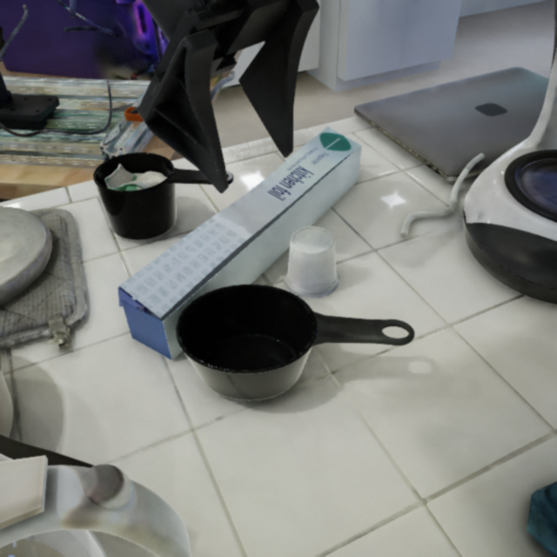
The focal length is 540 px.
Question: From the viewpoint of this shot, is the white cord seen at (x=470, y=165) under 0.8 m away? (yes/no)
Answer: yes

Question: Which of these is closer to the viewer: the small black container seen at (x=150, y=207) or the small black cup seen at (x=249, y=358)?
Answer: the small black cup

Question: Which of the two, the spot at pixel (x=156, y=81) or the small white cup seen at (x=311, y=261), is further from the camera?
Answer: the small white cup seen at (x=311, y=261)

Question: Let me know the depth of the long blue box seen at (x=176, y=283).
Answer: 0.415 m

